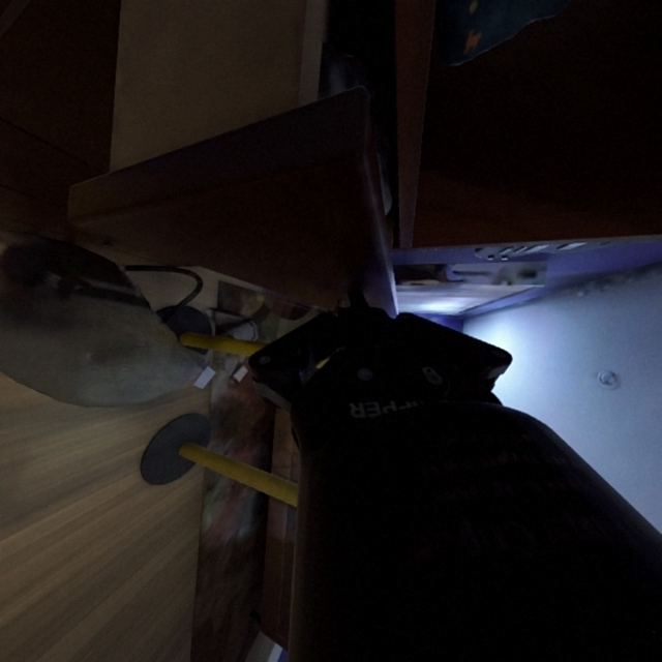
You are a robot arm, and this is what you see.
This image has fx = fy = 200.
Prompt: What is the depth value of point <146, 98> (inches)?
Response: roughly 3.0 inches

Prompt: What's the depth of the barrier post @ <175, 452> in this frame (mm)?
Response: roughly 1020 millimetres

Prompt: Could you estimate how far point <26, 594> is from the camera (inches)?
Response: roughly 25.8 inches

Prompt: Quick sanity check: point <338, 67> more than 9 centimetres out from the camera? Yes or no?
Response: yes

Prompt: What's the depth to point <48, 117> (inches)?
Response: roughly 5.9 inches

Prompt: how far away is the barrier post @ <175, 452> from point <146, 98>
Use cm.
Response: roughly 140.3 centimetres

